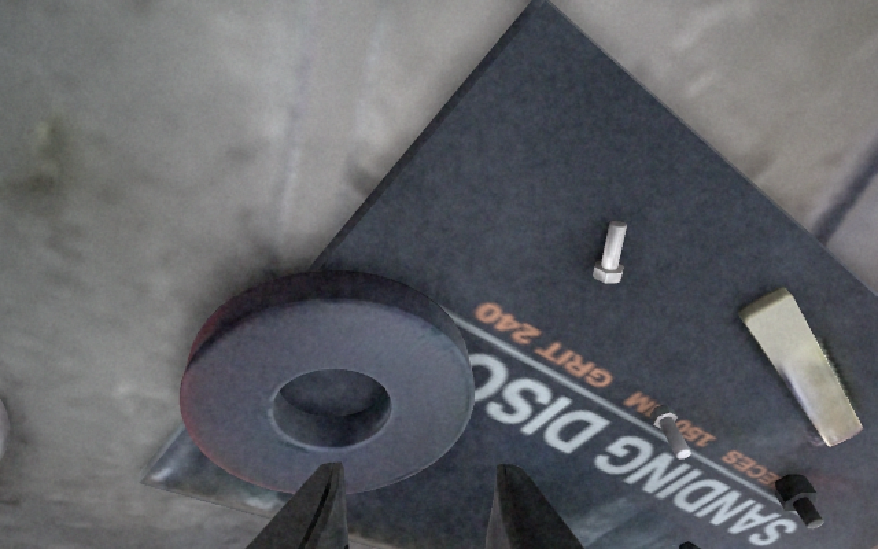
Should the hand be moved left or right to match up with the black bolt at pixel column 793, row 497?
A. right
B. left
A
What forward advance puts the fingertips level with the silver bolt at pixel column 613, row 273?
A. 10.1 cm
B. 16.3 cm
A
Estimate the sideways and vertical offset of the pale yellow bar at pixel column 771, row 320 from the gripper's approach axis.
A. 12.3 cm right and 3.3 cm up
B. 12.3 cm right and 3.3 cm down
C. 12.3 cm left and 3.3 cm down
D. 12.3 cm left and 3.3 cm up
B
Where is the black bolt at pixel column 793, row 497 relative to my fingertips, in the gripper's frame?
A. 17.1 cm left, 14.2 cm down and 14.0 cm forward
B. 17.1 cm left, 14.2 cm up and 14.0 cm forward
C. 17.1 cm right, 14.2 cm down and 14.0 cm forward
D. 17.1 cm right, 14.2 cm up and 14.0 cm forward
C
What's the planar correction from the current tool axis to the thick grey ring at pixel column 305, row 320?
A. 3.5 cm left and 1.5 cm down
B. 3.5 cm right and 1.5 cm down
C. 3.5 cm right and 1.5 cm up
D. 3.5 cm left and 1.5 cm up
A
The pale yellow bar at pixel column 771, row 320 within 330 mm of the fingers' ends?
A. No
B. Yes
B
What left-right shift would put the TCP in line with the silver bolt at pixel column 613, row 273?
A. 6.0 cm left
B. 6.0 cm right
B
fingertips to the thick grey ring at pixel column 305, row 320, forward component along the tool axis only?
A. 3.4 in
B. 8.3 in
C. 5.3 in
A
